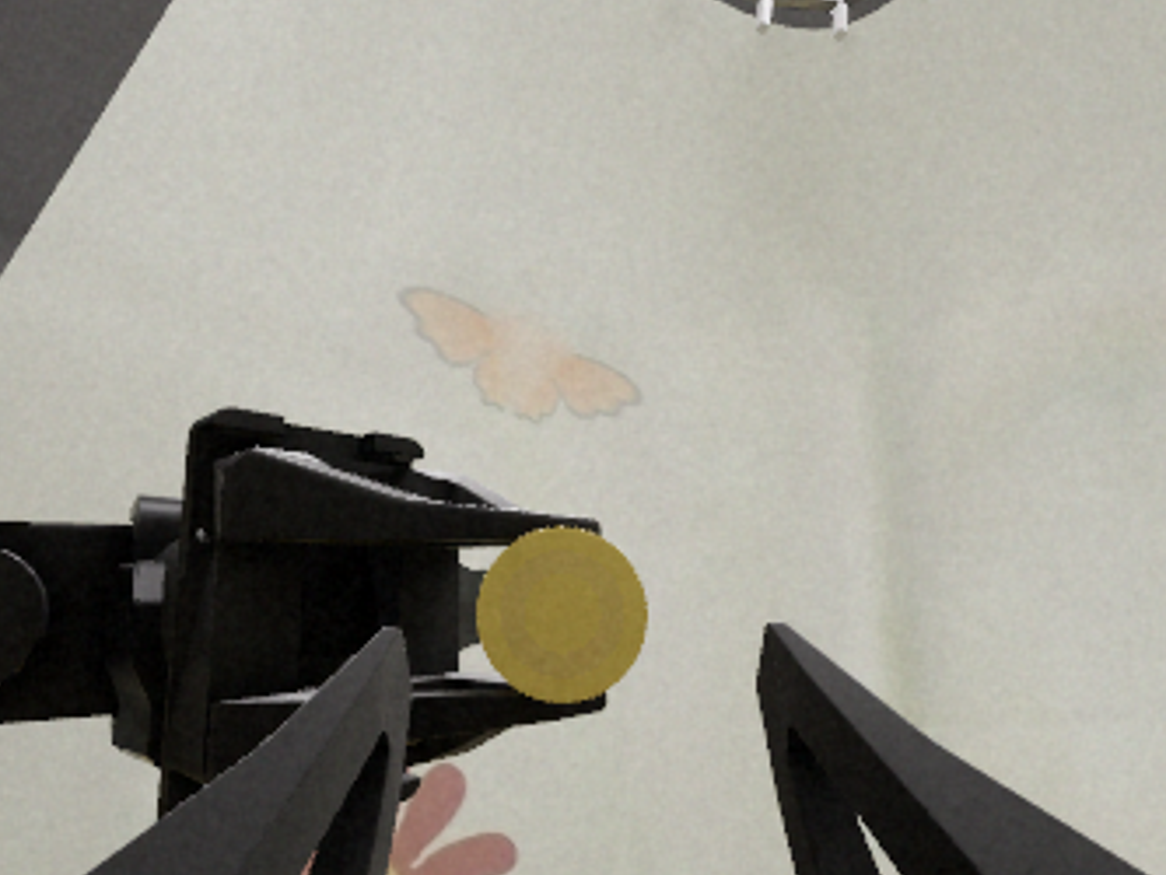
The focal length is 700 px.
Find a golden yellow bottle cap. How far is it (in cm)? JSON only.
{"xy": [561, 586], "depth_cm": 11.9}
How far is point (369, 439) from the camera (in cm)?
20.4
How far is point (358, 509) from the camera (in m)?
0.138
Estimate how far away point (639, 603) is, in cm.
11.8
